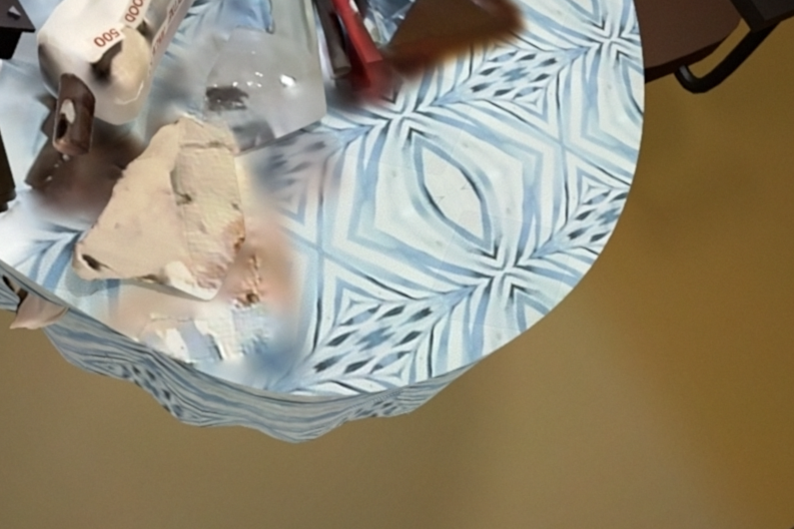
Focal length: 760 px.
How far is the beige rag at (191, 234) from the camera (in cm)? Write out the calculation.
True size: about 10.3 cm
Endpoints: (115, 185), (233, 262)
Apparent size = sqrt((233 - 115)^2 + (262 - 185)^2) = 141 px
Depth = focal length * true size / apparent size = 760 * 10.3 / 141 = 55.5 cm
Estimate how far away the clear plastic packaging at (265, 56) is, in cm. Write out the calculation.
True size: about 8.9 cm
Endpoints: (214, 63), (319, 50)
Apparent size = sqrt((319 - 214)^2 + (63 - 50)^2) = 106 px
Depth = focal length * true size / apparent size = 760 * 8.9 / 106 = 63.8 cm
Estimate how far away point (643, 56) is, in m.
1.252
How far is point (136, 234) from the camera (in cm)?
56.1
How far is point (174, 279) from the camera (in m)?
0.559
